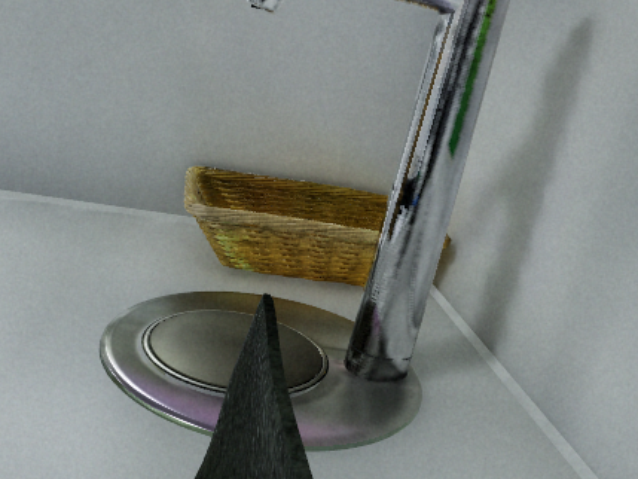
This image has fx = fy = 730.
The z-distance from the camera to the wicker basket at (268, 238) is 63.7 centimeters.
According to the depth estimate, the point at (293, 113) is 76.5 centimeters from the camera.
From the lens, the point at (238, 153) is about 76.8 centimeters away.
